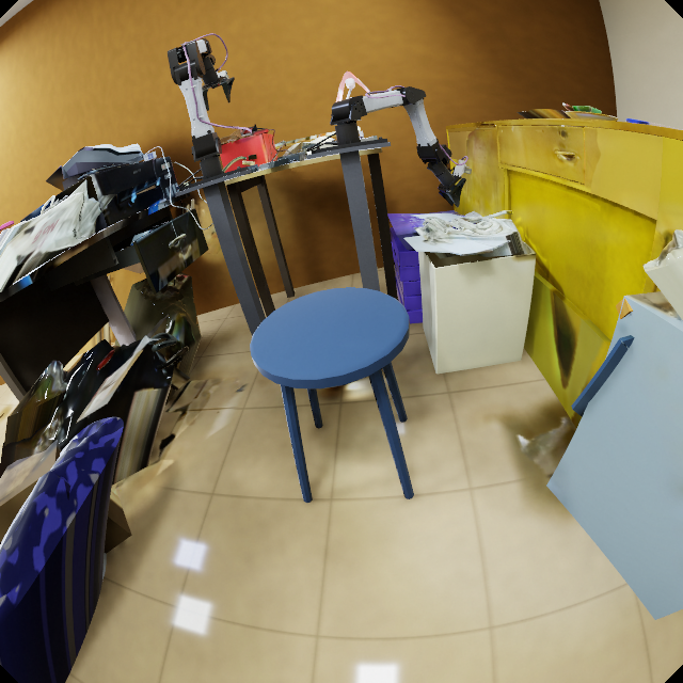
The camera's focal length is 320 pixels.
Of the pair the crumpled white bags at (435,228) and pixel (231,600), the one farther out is the crumpled white bags at (435,228).
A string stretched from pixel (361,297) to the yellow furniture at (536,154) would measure 72.1 cm.
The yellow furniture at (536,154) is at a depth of 74.0 cm.
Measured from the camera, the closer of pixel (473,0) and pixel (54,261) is pixel (54,261).
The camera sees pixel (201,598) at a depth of 57.2 cm.
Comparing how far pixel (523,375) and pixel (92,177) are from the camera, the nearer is pixel (92,177).
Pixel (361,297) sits 69.2 cm from the camera.
